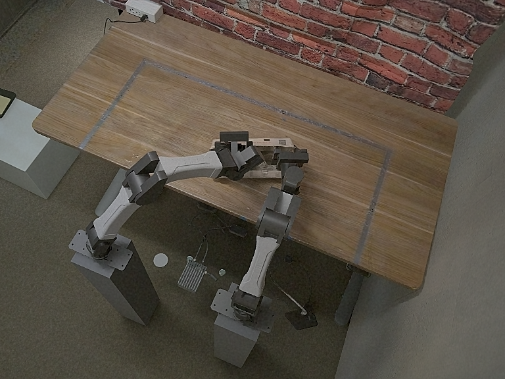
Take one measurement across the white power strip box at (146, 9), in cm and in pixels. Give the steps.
Actual span ≈ 15.1 cm
Edges: (126, 2), (161, 15)
Apparent span = √((161 − 126)² + (15 − 2)²) = 37 px
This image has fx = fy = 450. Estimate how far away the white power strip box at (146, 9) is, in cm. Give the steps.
Depth = focal length × actual span ÷ apparent span = 450 × 15.1 ÷ 37 = 183.6 cm
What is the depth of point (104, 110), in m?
1.690
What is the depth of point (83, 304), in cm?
220.8
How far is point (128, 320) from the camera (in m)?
2.189
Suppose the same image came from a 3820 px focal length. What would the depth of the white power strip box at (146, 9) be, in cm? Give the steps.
Depth = focal length × actual span ÷ apparent span = 3820 × 15.1 ÷ 37 = 1559.0 cm
